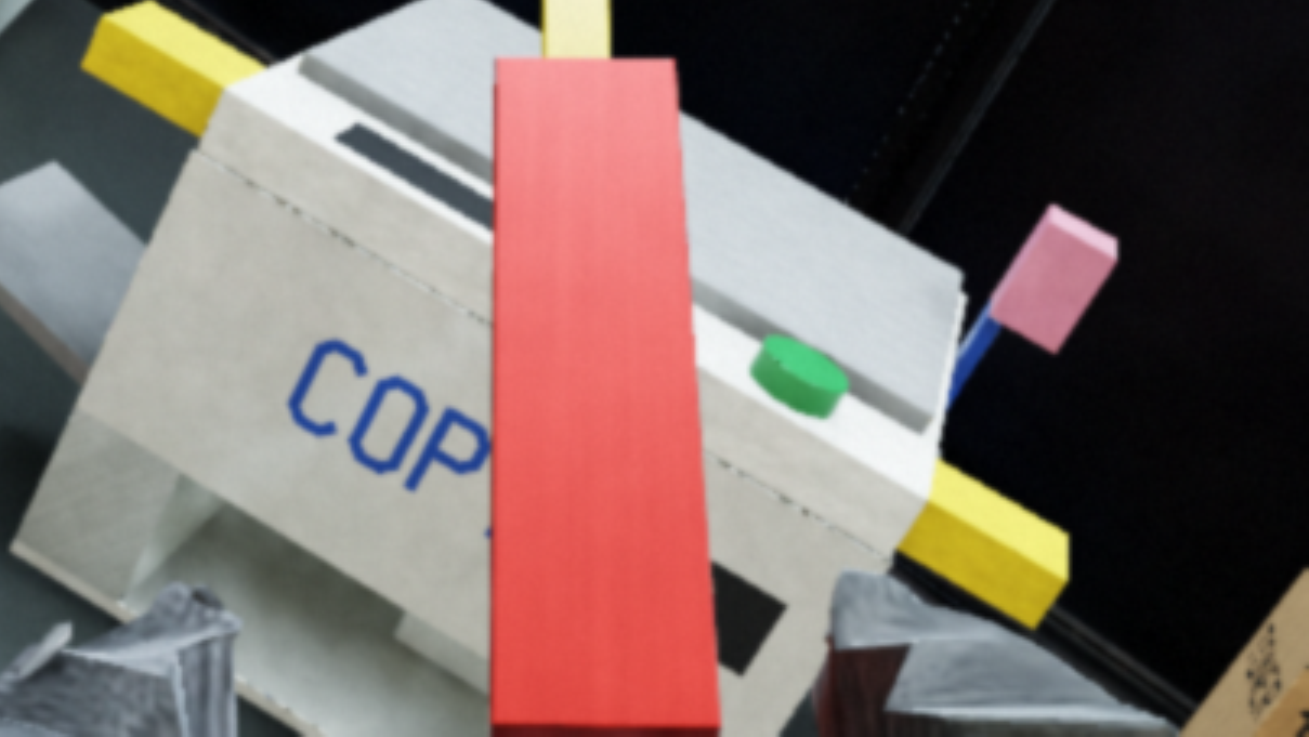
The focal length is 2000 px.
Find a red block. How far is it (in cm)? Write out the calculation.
Position in the image: (563, 378)
Opposite edges: (494, 269), (688, 269)
Apparent span = 688 - 494 = 194 px
Real span ≈ 1.5 cm
Depth = focal length * real span / apparent span = 2000 * 1.5 / 194 = 15.5 cm
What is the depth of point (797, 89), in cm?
69.9
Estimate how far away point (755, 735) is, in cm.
42.6
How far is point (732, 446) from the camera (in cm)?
41.0
